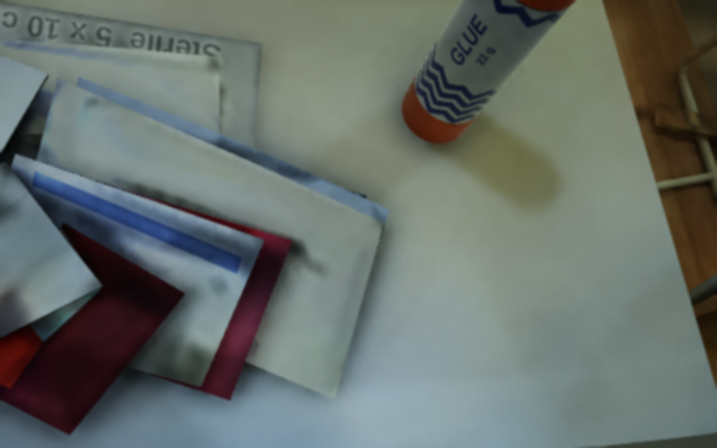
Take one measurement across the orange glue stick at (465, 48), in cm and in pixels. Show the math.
Physical span ≈ 2.6 cm
Edge pixels: (443, 29), (505, 82)
Apparent span = √((505 − 443)² + (82 − 29)²) = 82 px
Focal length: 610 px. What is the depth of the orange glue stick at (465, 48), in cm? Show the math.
Depth = focal length × physical span ÷ apparent span = 610 × 2.6 ÷ 82 = 19.3 cm
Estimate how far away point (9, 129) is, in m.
0.174
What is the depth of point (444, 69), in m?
0.192
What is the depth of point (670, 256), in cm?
23.7
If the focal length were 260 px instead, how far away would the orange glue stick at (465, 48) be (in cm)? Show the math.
Depth = focal length × physical span ÷ apparent span = 260 × 2.6 ÷ 82 = 8.2 cm
